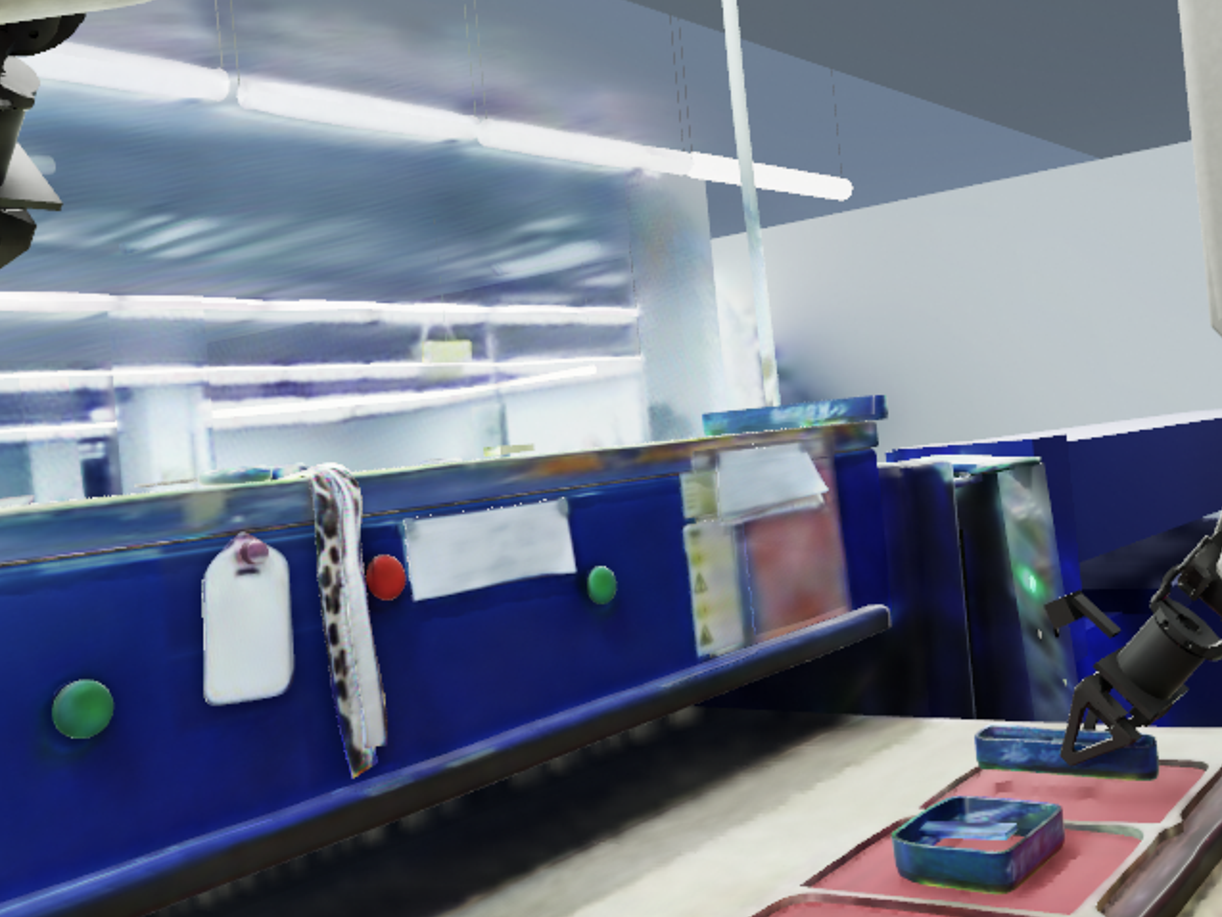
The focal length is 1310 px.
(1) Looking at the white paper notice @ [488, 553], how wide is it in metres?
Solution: 0.065
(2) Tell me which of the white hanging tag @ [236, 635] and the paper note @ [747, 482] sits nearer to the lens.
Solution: white hanging tag
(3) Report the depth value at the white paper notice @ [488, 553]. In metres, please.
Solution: 1.100
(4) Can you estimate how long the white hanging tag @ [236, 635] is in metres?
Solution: 0.113
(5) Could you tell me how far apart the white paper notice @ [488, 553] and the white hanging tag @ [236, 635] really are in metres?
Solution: 0.248
